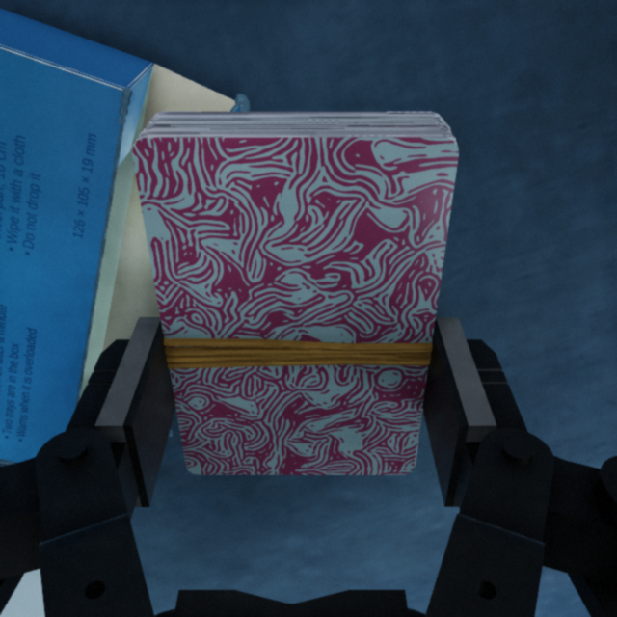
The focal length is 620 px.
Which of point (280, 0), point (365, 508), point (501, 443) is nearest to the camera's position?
point (501, 443)

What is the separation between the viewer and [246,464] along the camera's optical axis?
157 mm

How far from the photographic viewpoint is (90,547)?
0.082 metres

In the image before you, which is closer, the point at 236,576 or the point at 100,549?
the point at 100,549

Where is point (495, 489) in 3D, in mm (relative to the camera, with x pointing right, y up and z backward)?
(29, -28, -97)

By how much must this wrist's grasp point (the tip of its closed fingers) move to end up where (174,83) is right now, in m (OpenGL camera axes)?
(-0.034, 0.072, -0.023)

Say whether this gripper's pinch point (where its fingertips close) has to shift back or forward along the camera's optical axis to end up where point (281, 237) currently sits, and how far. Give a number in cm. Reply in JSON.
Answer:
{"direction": "back", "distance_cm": 2.5}

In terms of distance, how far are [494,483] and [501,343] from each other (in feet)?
0.428

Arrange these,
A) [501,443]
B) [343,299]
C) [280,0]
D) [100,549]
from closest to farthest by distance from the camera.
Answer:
[100,549]
[501,443]
[343,299]
[280,0]

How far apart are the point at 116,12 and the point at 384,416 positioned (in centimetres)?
12.4

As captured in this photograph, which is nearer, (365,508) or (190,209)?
(190,209)

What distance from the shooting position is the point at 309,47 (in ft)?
0.542

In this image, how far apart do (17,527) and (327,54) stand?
134 mm

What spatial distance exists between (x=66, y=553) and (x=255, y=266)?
0.062 m

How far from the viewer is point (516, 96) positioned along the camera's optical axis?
17.3cm

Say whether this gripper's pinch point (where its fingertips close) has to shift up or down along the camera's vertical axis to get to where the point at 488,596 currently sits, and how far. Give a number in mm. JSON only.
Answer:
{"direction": "down", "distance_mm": 26}

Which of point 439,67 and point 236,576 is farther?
point 236,576

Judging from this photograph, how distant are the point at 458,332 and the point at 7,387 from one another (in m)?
0.137

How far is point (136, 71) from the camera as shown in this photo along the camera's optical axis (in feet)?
0.502

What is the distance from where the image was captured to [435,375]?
5.14 inches

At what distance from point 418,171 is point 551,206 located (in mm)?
97

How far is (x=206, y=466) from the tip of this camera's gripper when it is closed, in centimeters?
4.0

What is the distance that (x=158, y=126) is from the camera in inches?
4.47

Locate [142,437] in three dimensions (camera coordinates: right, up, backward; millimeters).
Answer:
(-31, -24, -116)

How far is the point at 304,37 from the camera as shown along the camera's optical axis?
164mm

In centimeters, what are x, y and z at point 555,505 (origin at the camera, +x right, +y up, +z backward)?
(4.0, -3.2, -10.0)

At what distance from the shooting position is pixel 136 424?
0.369ft
